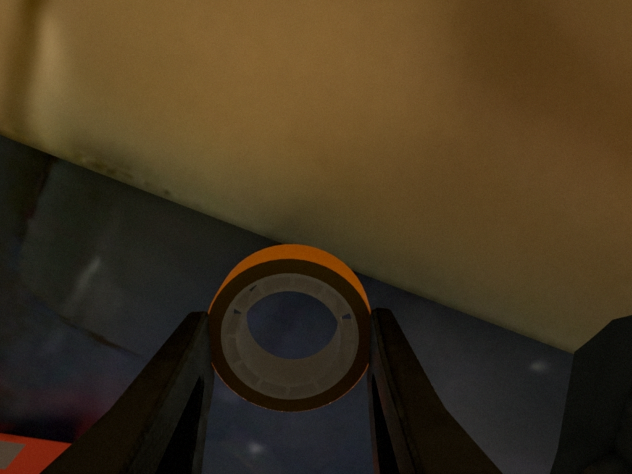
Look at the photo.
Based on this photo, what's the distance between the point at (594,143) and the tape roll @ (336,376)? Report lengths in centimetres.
9.8 cm

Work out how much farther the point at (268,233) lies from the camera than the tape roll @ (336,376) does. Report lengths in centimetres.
2.1 cm

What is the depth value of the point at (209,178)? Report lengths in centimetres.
12.7 cm

